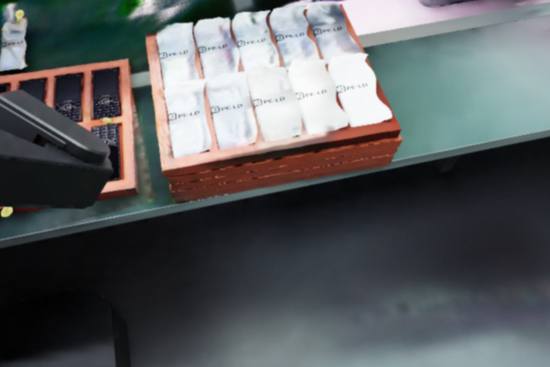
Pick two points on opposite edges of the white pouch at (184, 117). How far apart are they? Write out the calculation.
Physical size ≈ 6.5 cm
Endpoints: (168, 119), (205, 116)
Apparent size = √((205 - 168)² + (119 - 116)²) = 37 px
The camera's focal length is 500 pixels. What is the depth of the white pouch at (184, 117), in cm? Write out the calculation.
Distance from the camera = focal length · physical size / apparent size = 500 · 6.5 / 37 = 87.8 cm
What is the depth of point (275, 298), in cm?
154.8
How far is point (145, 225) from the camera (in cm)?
170.1
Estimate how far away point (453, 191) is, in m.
1.744
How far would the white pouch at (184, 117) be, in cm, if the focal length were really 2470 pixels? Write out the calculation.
Distance from the camera = focal length · physical size / apparent size = 2470 · 6.5 / 37 = 433.9 cm
